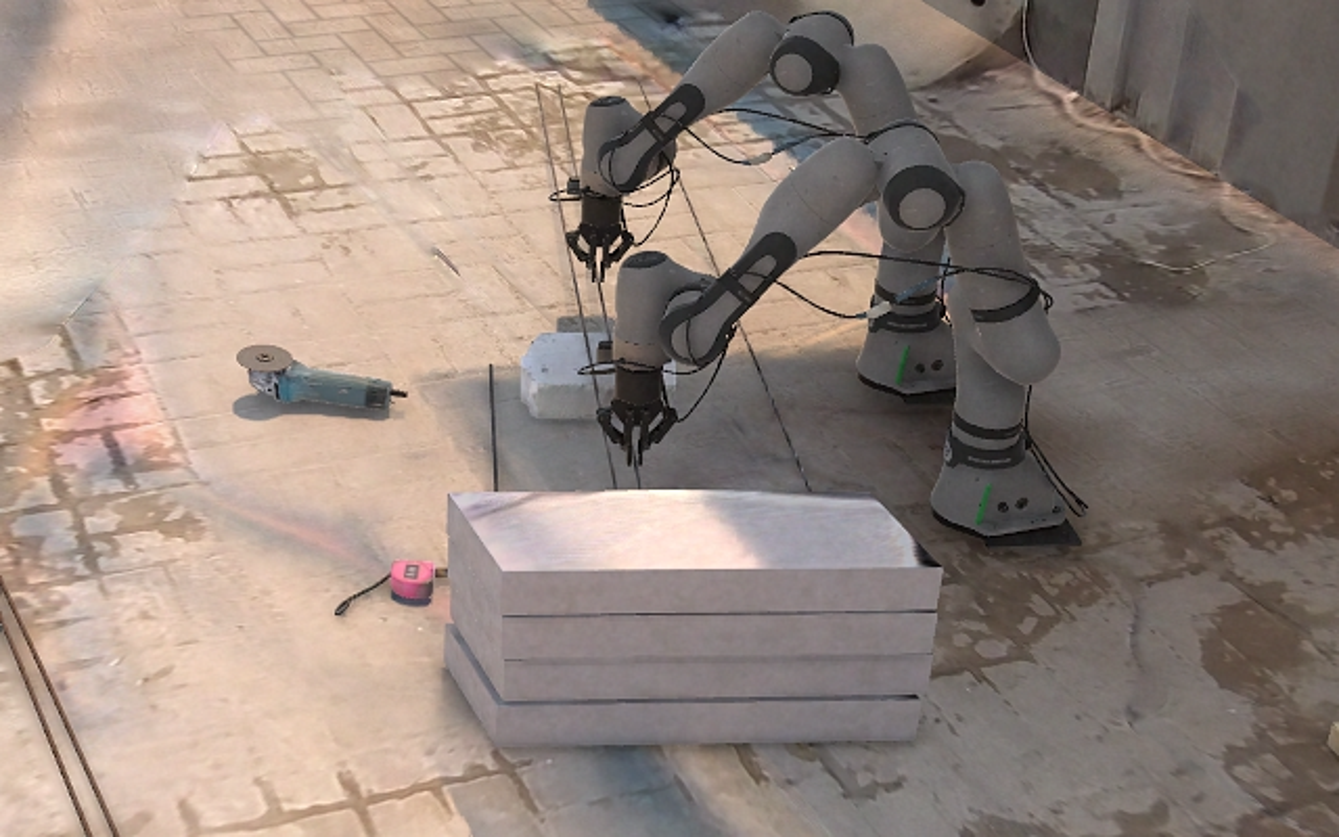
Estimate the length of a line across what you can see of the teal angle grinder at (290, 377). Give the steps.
Actual size ≈ 27.3 cm
Opposite edges: (236, 361), (387, 407)
Size in the image = √((387 − 236)² + (407 − 361)²) = 158 px
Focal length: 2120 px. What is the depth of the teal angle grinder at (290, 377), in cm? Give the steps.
Distance = focal length × actual size ÷ size in the image = 2120 × 27.3 ÷ 158 = 366.3 cm
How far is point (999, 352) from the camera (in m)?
3.277
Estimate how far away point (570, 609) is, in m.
2.836
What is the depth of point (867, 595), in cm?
288.1
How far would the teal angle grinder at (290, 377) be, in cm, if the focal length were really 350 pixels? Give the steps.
Distance = focal length × actual size ÷ size in the image = 350 × 27.3 ÷ 158 = 60.5 cm
